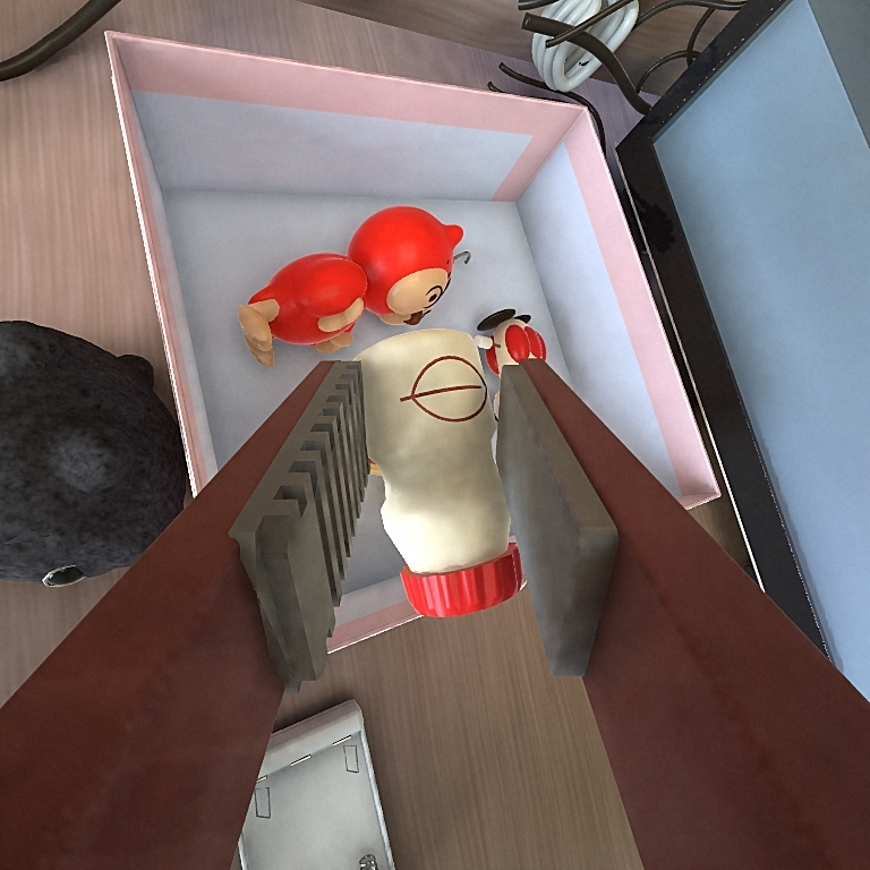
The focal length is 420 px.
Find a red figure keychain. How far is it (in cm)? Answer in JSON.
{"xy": [383, 281], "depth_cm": 17.2}
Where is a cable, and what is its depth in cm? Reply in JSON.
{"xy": [69, 30], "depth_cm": 17.7}
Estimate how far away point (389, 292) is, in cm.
17.5
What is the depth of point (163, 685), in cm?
2.2
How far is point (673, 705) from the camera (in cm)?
2.5
